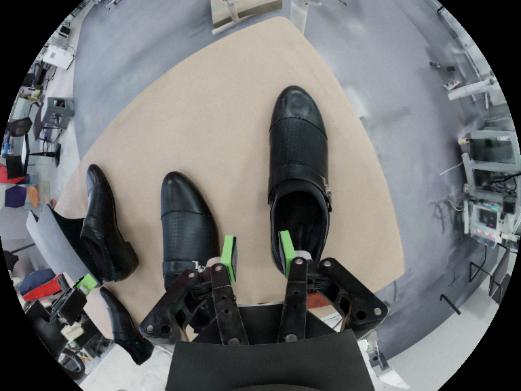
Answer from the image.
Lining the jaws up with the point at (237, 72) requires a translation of 3 cm to the left and 20 cm up.
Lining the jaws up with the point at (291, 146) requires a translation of 4 cm to the right and 7 cm up.
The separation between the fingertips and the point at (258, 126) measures 19 cm.
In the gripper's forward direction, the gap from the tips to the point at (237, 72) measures 19 cm.
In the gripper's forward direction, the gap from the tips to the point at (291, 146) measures 8 cm.
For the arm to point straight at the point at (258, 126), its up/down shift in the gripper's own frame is 10 cm up.
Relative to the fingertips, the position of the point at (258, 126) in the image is higher.
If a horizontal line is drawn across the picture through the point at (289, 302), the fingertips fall above it.
